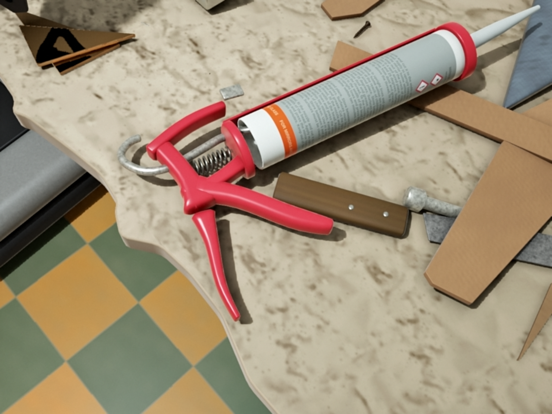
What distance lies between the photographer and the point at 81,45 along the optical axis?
52.4 centimetres

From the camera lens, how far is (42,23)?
538mm

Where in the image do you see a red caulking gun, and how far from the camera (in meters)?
(385,78), 0.472 meters

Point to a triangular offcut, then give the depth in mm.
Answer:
(67, 62), 519 mm

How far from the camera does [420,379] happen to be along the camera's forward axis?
419 mm

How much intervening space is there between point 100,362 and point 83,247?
285 millimetres

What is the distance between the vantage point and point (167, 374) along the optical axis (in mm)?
1217

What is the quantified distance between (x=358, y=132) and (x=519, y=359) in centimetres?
23.8

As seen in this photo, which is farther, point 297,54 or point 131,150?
point 297,54

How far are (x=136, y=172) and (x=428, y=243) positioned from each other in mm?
255

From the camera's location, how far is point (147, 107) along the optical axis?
50.9cm

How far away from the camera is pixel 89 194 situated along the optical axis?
139.4 cm

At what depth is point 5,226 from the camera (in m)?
1.17

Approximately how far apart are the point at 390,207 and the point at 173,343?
907mm

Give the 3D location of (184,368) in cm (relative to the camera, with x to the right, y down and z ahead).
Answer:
(-20.6, 36.5, 122.6)

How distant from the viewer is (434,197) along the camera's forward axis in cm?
48.9

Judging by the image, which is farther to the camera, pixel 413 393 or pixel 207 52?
pixel 207 52

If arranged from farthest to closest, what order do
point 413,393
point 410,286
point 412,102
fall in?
point 412,102
point 410,286
point 413,393

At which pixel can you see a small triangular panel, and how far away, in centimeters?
(65,43), 52.3 centimeters

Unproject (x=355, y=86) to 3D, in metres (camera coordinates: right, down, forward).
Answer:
(0.068, -0.104, 0.466)
